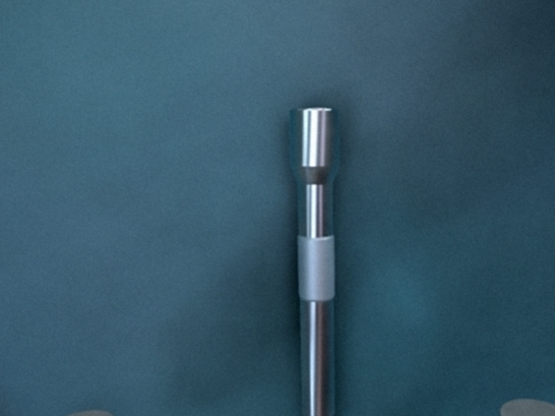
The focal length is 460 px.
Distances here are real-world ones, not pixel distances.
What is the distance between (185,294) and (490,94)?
13.7 centimetres

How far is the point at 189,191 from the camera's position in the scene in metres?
0.177

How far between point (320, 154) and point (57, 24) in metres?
0.105

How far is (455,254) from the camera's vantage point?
171 millimetres

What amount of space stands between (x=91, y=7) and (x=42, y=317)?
118mm

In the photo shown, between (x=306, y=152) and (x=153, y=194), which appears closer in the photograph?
(x=306, y=152)

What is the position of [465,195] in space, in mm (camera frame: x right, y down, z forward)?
(71, -5, 167)

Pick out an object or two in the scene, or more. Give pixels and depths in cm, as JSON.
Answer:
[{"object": "steel extension bar", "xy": [310, 132], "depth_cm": 15.5}]

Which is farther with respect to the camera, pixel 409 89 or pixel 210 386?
pixel 210 386

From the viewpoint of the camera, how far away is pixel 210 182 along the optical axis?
176mm

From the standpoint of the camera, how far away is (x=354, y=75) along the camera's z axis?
166mm

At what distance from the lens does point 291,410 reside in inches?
7.29

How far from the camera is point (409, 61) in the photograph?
0.163 m

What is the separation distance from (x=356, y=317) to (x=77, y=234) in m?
0.111

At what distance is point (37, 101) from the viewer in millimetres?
178

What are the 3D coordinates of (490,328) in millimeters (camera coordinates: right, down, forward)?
(84, 48, 173)

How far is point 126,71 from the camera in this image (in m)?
0.173

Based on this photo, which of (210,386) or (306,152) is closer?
(306,152)
